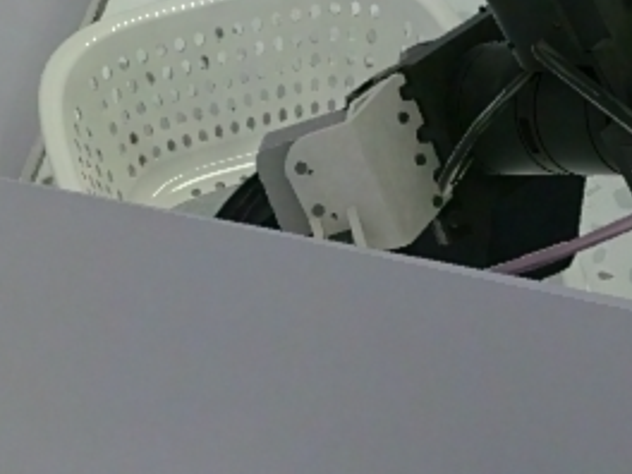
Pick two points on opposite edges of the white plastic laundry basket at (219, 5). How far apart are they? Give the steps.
Real size ≈ 23.9 cm
Edge pixels: (44, 145), (447, 1)
Apparent size = √((447 - 44)² + (145 - 1)²) = 428 px
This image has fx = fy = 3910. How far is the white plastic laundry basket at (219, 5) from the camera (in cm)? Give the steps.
Distance = focal length · real size / apparent size = 3910 · 23.9 / 428 = 218.3 cm
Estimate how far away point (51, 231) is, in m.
1.019
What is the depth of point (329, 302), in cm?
101.3
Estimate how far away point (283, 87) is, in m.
2.269
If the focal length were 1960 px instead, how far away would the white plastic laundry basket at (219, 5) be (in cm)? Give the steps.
Distance = focal length · real size / apparent size = 1960 · 23.9 / 428 = 109.4 cm
